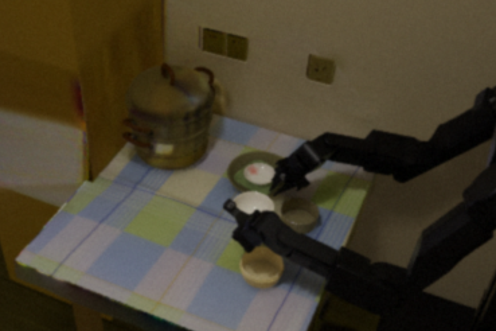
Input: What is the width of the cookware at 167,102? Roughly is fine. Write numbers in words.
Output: eighteen centimetres
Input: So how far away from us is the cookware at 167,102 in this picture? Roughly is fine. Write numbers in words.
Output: two hundred nine centimetres
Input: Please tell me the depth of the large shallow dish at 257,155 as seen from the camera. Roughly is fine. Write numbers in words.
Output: two hundred twenty-eight centimetres
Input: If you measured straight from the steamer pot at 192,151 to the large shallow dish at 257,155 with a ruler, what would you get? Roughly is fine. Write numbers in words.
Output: twenty-two centimetres
